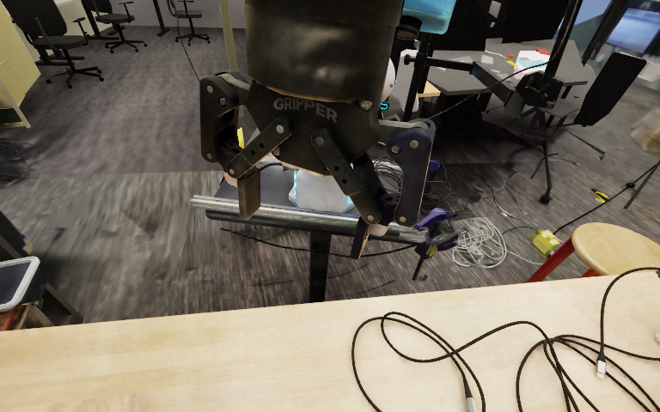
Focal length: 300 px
camera-to-black cable @ <600, 366> distance: 0.43 m
line length the black cable @ <600, 366> to point <246, 251>: 1.64 m
camera proximity point <264, 72> vs point <246, 251>: Point <264, 72>
point <458, 218> ↔ point <196, 331> distance: 0.66 m
